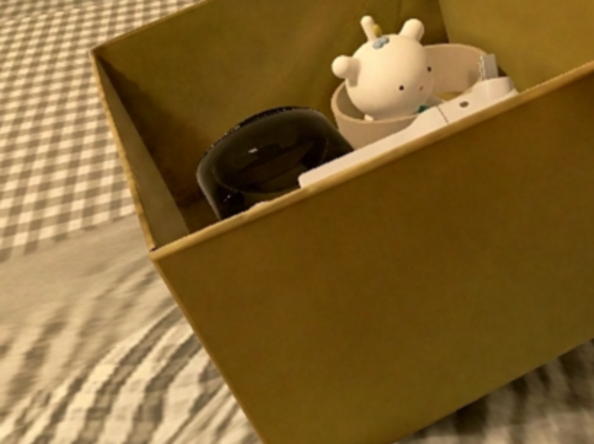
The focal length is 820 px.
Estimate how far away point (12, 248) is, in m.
0.50
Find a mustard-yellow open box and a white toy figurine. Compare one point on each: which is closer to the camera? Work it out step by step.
Mustard-yellow open box: at (315, 319), depth ≈ 23.7 cm
White toy figurine: at (400, 90), depth ≈ 38.5 cm
Compare the depths: 23.7 < 38.5
Closer to the camera: mustard-yellow open box
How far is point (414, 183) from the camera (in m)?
0.23
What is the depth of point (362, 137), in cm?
39.9
